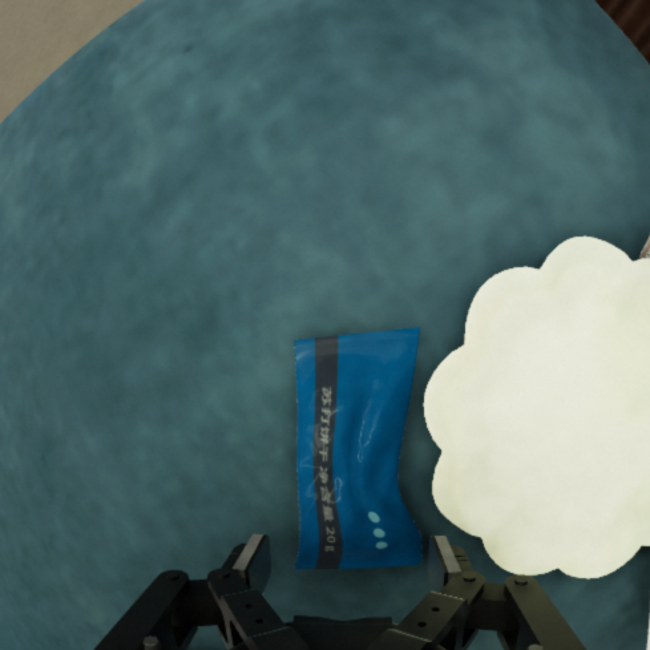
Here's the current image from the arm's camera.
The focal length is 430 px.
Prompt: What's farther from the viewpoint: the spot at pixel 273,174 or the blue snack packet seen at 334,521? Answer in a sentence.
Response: Measured from the camera, the farther of the spot at pixel 273,174 and the blue snack packet seen at 334,521 is the spot at pixel 273,174.

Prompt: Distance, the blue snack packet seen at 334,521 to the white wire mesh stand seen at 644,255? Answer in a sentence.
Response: The distance of the blue snack packet seen at 334,521 from the white wire mesh stand seen at 644,255 is about 19.9 cm.

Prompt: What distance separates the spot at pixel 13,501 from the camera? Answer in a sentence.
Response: The distance from the camera to the spot at pixel 13,501 is 22.6 cm.

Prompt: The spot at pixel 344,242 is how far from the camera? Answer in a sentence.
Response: The distance from the camera to the spot at pixel 344,242 comes out to 19.9 cm.

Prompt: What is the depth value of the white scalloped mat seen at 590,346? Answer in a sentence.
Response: The white scalloped mat seen at 590,346 appears at a camera distance of 17.6 cm.

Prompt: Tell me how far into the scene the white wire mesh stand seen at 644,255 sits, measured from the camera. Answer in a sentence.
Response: The z-distance from the camera to the white wire mesh stand seen at 644,255 is 16.9 cm.

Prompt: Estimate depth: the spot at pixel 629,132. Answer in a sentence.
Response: Looking through the camera, the spot at pixel 629,132 is about 18.0 cm away.

